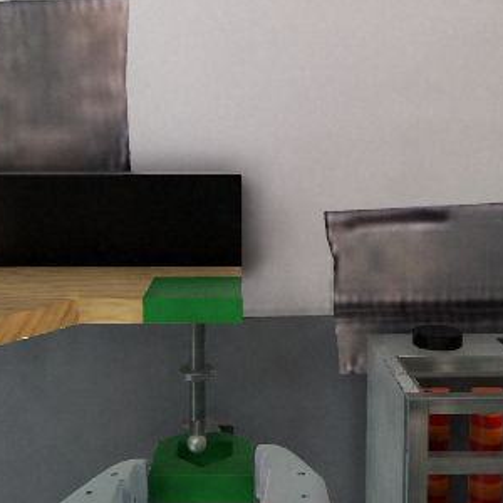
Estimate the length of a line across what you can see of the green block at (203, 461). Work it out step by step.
True span ≈ 2.4 cm
Endpoints: (152, 461), (253, 461)
Span in pixels = 253 - 152 = 101 px
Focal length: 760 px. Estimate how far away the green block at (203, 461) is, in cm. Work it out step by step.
Distance from the camera = focal length × true span / span in pixels = 760 × 2.4 / 101 = 18.1 cm
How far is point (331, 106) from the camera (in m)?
0.226
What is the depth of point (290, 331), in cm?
23.1
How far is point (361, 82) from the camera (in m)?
0.226
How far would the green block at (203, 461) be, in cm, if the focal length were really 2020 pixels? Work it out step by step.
Distance from the camera = focal length × true span / span in pixels = 2020 × 2.4 / 101 = 48.0 cm
